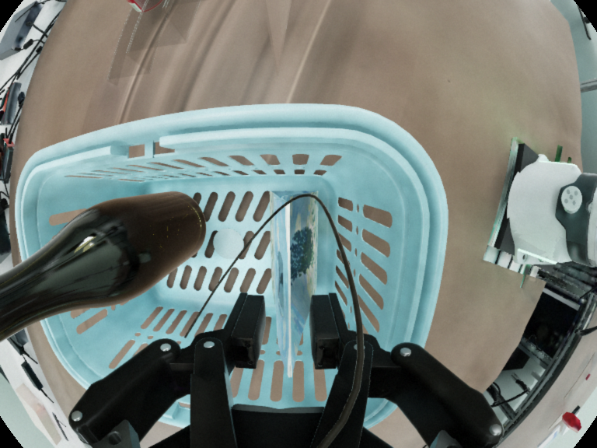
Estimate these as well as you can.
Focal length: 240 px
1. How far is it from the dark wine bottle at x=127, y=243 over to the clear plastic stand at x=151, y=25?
221 mm
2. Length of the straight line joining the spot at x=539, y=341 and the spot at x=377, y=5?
1384 mm
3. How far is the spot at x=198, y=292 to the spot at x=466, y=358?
481 mm
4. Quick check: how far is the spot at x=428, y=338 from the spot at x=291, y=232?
295 mm
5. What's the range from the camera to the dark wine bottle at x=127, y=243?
140 mm
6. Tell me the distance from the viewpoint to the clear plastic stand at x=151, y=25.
159 mm
